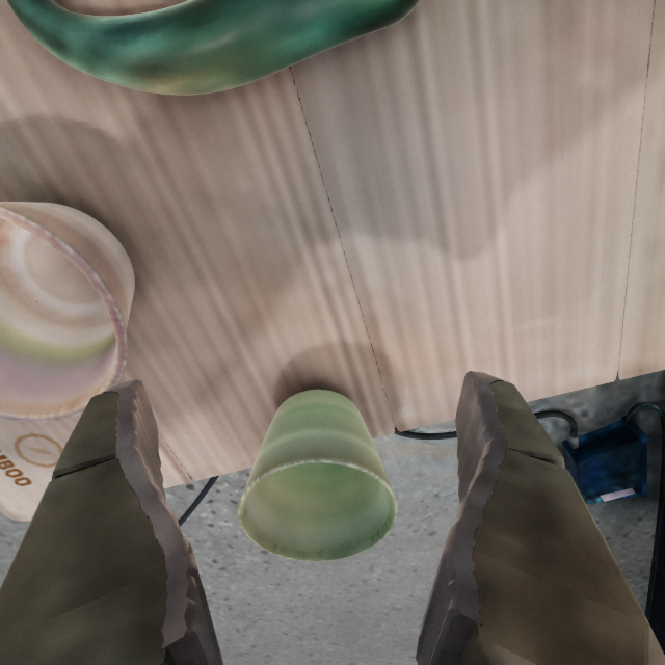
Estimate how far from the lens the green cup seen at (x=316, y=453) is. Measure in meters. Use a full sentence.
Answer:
The camera sees the green cup seen at (x=316, y=453) at a depth of 0.191 meters.
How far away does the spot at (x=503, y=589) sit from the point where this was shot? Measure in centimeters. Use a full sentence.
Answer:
In this image, the depth of the spot at (x=503, y=589) is roughly 6.7 centimeters.
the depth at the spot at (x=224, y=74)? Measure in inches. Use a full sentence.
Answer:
In this image, the depth of the spot at (x=224, y=74) is roughly 5.9 inches.
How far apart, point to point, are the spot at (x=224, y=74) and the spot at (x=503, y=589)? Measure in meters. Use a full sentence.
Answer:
The spot at (x=224, y=74) and the spot at (x=503, y=589) are 0.170 meters apart.
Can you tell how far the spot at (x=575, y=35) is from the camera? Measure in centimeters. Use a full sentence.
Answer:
Along the camera's viewing axis, the spot at (x=575, y=35) is 16.7 centimeters out.
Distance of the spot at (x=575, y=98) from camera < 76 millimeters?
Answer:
No.
